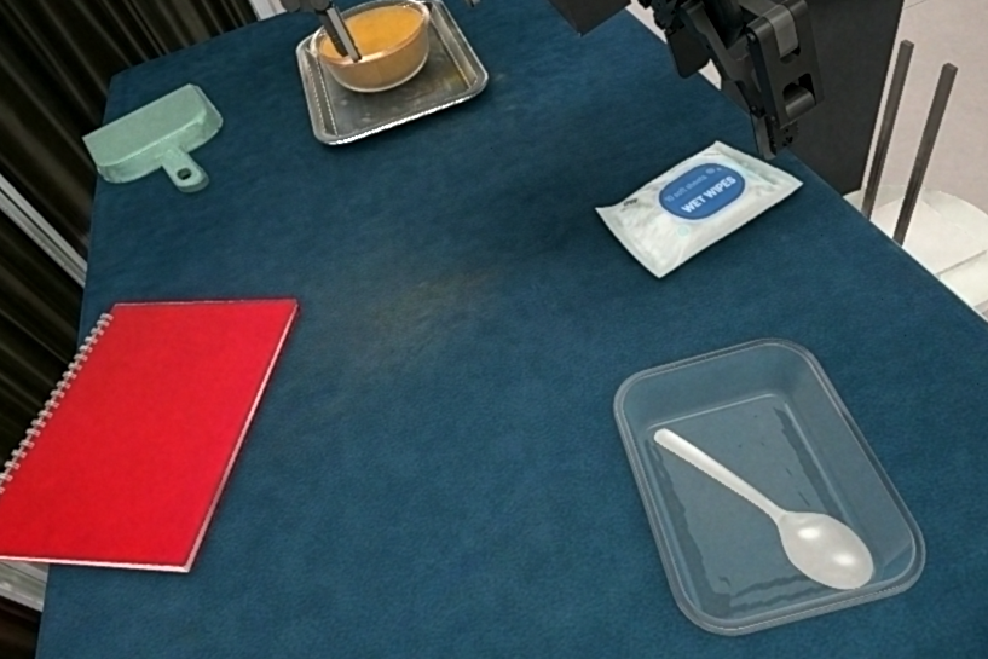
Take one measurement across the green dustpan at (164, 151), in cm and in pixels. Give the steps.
Actual size ≈ 13.1 cm
Endpoints: (107, 180), (222, 123)
Size in pixels = √((222 - 107)² + (180 - 123)²) = 128 px
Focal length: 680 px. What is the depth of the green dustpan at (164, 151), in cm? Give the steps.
Distance = focal length × actual size / size in pixels = 680 × 13.1 / 128 = 69.6 cm
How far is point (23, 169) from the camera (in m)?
0.88
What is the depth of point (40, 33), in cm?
86.3
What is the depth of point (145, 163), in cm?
72.0
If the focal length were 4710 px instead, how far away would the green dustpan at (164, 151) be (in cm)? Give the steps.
Distance = focal length × actual size / size in pixels = 4710 × 13.1 / 128 = 482.0 cm
